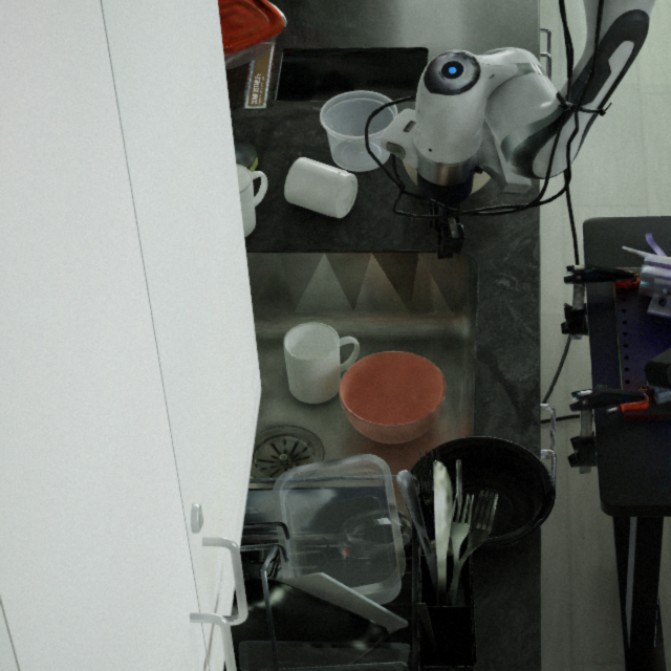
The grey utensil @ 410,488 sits 221 cm from the camera.
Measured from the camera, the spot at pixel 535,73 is 251 cm away.
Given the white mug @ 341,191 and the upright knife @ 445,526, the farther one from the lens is the white mug.
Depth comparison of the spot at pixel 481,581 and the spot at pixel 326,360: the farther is the spot at pixel 326,360.
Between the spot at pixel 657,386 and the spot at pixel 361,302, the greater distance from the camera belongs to the spot at pixel 361,302.
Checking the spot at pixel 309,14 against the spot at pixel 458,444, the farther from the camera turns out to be the spot at pixel 309,14.
